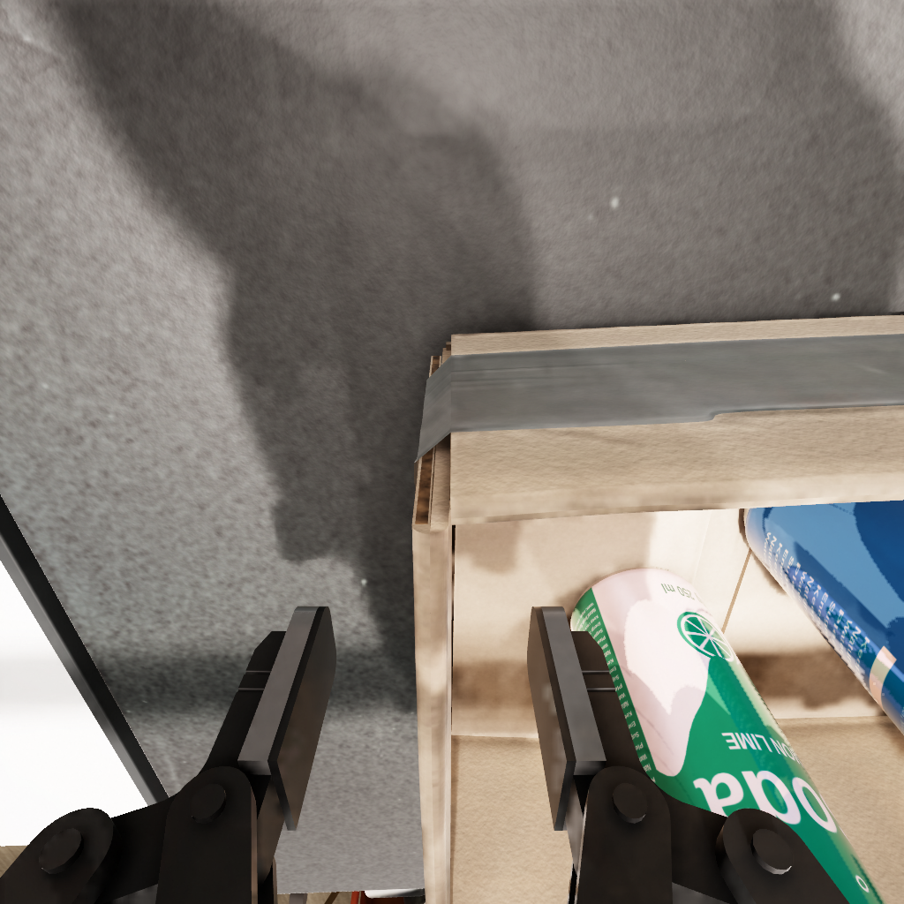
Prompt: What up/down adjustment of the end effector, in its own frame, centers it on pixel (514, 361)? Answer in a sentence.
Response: Move 5.5 centimeters up.

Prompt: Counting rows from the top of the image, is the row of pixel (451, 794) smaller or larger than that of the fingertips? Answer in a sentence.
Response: The row number is larger for pixel (451, 794).

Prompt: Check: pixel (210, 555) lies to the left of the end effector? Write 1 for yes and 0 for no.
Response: 1

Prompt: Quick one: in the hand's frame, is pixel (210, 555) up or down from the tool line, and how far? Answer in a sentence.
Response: Go 3.7 centimeters down.

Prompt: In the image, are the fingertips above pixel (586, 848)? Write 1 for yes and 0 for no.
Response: 1.

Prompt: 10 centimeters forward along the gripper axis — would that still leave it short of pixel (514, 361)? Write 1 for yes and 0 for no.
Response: 0

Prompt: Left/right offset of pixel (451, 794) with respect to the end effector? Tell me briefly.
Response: Roughly 0.5 centimeters right for pixel (451, 794).

